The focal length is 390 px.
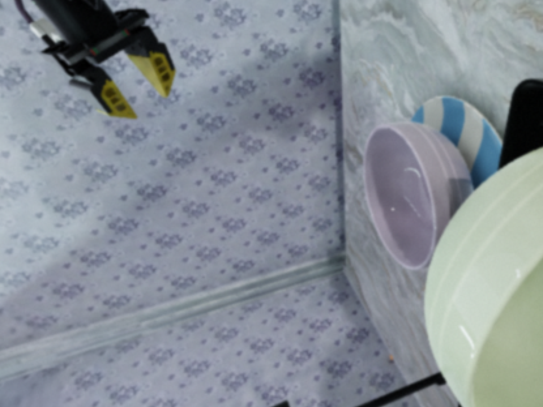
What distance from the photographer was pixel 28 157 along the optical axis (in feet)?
2.346

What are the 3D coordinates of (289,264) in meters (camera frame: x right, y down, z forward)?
(0.053, 0.146, 0.954)

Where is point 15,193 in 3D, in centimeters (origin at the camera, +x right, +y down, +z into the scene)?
(-39.9, -1.8, 74.2)

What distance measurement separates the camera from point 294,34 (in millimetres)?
680

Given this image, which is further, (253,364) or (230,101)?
(253,364)

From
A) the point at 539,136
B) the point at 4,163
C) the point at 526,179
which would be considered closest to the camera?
the point at 526,179

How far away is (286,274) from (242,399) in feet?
0.908

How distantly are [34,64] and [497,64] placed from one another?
635mm

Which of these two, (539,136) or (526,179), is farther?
(539,136)

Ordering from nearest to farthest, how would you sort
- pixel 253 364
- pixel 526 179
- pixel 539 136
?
pixel 526 179
pixel 539 136
pixel 253 364

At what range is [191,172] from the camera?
78.3cm

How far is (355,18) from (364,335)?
61.8 centimetres

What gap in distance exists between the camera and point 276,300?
3.079 feet

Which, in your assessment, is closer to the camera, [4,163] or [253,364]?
[4,163]

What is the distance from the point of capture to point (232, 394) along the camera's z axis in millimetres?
764

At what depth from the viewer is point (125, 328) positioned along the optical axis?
90.3 cm

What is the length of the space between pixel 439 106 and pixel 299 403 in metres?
0.595

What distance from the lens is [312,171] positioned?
0.833 m

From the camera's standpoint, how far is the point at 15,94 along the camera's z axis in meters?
0.664

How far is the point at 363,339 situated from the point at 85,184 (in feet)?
1.970

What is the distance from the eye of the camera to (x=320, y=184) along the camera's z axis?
85.4cm

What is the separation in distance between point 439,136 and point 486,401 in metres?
0.230

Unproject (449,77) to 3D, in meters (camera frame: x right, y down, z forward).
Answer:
(0.181, -0.128, 0.358)
